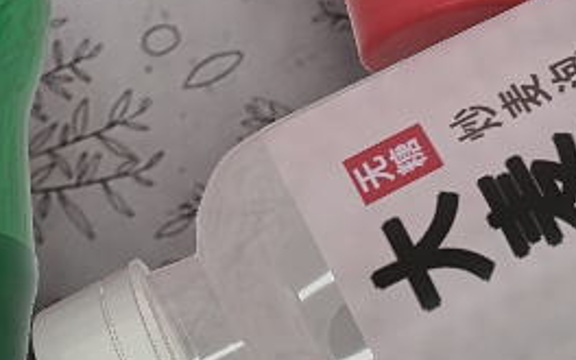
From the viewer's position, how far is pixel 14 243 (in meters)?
0.196

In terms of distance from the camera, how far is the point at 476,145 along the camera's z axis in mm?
169

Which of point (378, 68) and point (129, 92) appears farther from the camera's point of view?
point (129, 92)

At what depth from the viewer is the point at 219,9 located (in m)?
0.241

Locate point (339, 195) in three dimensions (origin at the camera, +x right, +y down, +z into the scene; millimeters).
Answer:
(7, 2, 170)

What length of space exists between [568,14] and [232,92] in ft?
0.247

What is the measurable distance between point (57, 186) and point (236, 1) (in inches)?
1.82

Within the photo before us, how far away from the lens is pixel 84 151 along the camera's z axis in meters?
0.236

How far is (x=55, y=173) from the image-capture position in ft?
0.771

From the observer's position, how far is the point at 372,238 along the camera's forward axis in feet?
0.547

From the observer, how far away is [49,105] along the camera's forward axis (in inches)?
9.41

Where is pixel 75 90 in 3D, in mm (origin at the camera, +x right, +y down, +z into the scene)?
(-38, -16, 239)

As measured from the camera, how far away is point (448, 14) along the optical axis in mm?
197

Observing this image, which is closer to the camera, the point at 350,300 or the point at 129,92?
the point at 350,300

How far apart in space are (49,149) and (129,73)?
0.020m
